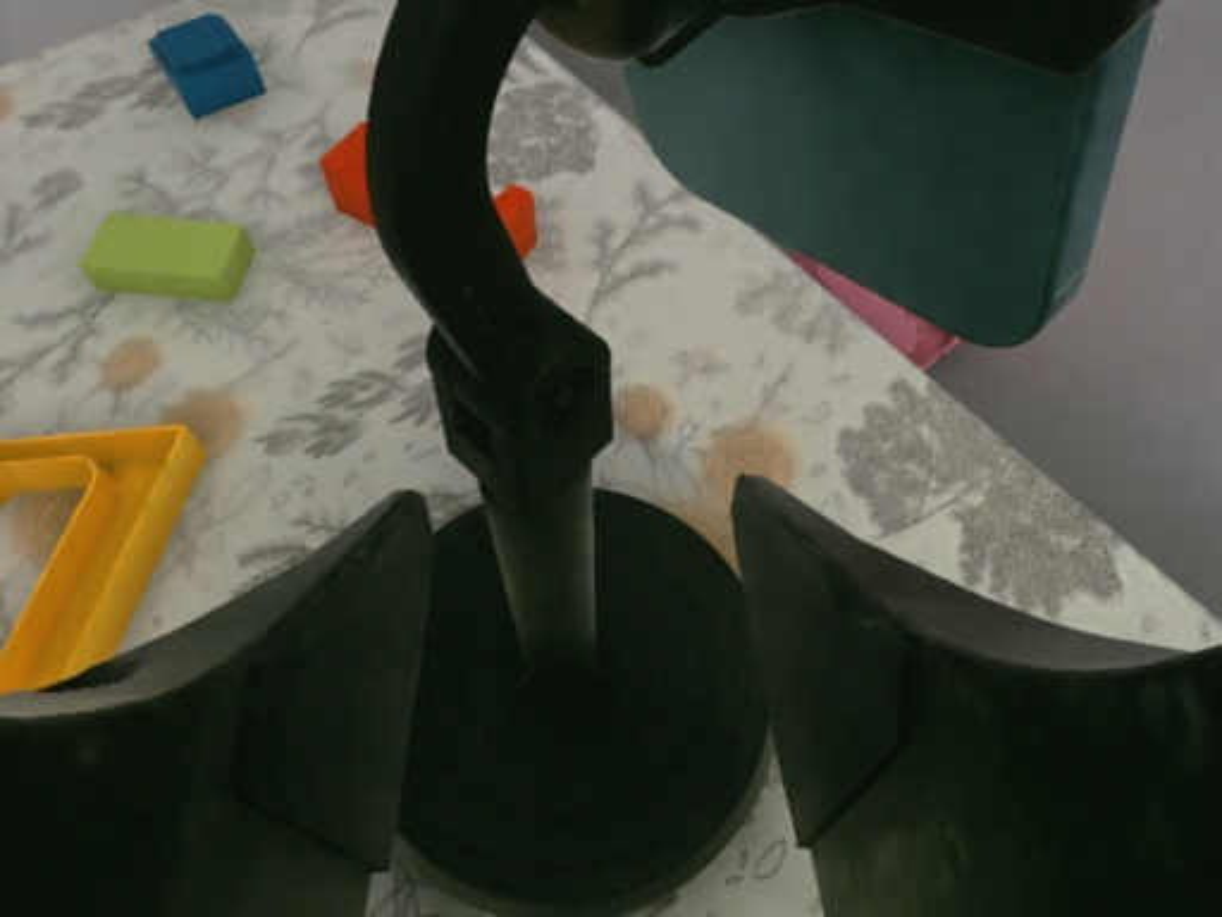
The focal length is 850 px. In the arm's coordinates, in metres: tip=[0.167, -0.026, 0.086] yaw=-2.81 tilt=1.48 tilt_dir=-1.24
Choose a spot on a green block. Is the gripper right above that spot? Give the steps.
Green block: at (192, 256)
Where the gripper would land: (586, 643)
Gap right in the image: about -0.132 m
Gap up in the image: about 0.145 m
Image right, in the arm's axes = (cos(yaw), sin(yaw)) = (cos(-2.81), sin(-2.81)) = (-0.946, -0.326)
Image up, in the arm's axes = (-sin(yaw), cos(yaw)) = (0.326, -0.946)
Move = gap right * image right + gap up * image up = -0.132 * (-0.946, -0.326) + 0.145 * (0.326, -0.946) = (0.172, -0.094) m
Target = tip + move = (0.167, -0.026) + (0.172, -0.094) = (0.339, -0.120) m
Distance to move = sqrt(0.172^2 + (-0.094)^2) = 0.196 m
Lined up (within 0.02 m)? 0.196 >= 0.02, so no
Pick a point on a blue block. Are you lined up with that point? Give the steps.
Blue block: at (213, 87)
Where the gripper would land: (586, 643)
Gap right in the image: about -0.143 m
Gap up in the image: about 0.242 m
Image right, in the arm's axes = (cos(yaw), sin(yaw)) = (cos(-2.81), sin(-2.81)) = (-0.946, -0.326)
Image up, in the arm's axes = (-sin(yaw), cos(yaw)) = (0.326, -0.946)
Move = gap right * image right + gap up * image up = -0.143 * (-0.946, -0.326) + 0.242 * (0.326, -0.946) = (0.214, -0.182) m
Target = tip + move = (0.167, -0.026) + (0.214, -0.182) = (0.381, -0.208) m
Distance to move = sqrt(0.214^2 + (-0.182)^2) = 0.281 m
Lined up (within 0.02 m)? 0.281 >= 0.02, so no
